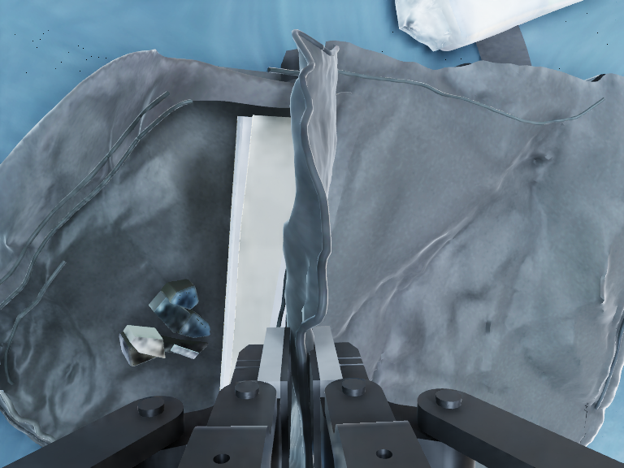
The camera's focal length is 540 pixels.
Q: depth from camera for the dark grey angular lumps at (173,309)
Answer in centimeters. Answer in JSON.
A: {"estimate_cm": 32.6}
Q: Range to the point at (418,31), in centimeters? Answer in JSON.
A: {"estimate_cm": 34.3}
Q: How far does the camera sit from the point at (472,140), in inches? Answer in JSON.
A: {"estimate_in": 12.5}
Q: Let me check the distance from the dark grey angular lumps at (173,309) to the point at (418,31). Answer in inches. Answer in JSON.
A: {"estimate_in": 9.1}
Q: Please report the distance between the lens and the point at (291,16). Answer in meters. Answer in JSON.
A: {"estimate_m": 0.338}
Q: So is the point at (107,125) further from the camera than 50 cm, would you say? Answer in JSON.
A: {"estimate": false}
